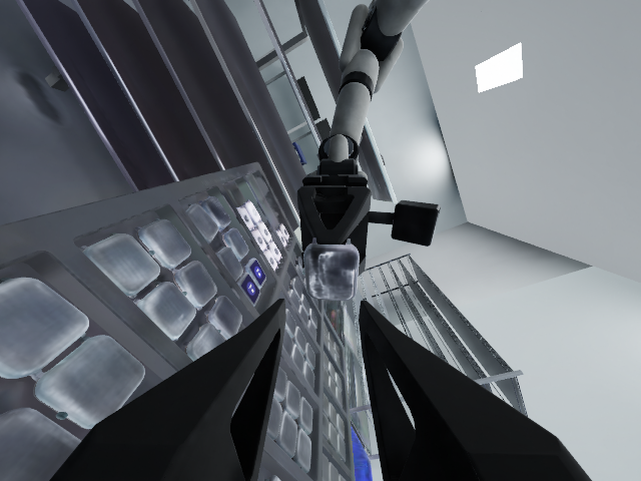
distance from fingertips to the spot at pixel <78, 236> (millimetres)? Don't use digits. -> one hundred sixty-five millimetres
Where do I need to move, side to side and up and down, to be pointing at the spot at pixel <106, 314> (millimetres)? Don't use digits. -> left by one hundred forty-four millimetres / down by twenty-two millimetres
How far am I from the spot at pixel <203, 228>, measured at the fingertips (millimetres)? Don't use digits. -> two hundred ten millimetres
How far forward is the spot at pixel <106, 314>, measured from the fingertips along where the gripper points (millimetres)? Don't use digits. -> seventeen millimetres
